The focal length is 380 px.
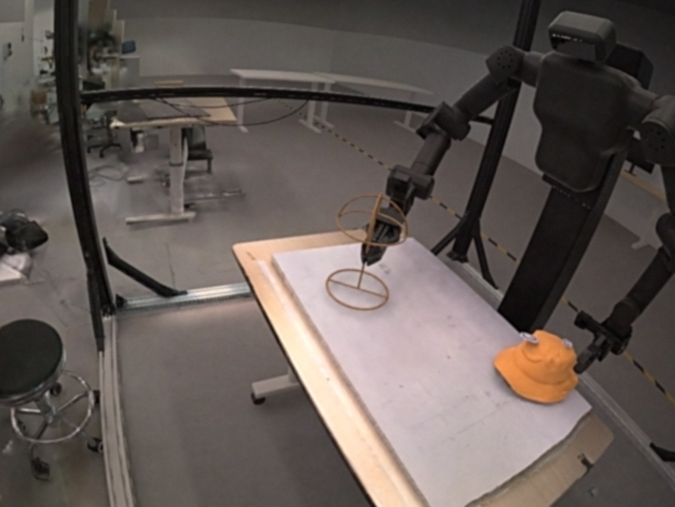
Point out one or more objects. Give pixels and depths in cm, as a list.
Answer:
- brown wire hat stand [377, 206]: 81.8 cm

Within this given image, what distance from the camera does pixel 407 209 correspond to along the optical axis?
1.027m

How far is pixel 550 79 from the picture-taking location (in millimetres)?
760

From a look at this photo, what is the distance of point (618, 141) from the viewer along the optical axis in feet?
2.243

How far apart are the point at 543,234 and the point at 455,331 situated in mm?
463

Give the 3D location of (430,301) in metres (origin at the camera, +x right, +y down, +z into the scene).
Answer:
(0.245, 0.125, 0.971)

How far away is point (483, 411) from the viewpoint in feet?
2.230

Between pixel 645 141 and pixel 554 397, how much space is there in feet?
1.953

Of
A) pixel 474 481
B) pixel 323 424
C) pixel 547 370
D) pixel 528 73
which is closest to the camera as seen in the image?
pixel 474 481

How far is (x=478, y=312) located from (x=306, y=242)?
555 millimetres

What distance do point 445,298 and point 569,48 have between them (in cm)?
70.9

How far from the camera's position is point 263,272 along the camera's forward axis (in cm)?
100.5

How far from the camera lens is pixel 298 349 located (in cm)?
78.6

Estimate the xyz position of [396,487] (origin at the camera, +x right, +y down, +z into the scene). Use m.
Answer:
(0.101, 0.387, 0.541)

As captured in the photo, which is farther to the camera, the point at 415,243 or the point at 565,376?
the point at 415,243

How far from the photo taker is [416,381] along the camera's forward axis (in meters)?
0.727

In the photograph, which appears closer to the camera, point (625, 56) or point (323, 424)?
point (323, 424)

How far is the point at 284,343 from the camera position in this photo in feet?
2.606
